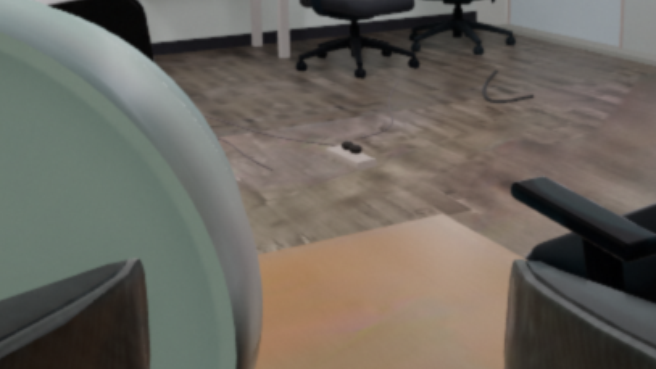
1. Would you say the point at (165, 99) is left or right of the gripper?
left
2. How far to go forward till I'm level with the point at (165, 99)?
0.039 m
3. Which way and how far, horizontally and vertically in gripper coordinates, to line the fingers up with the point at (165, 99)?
0.021 m left, 0.010 m up
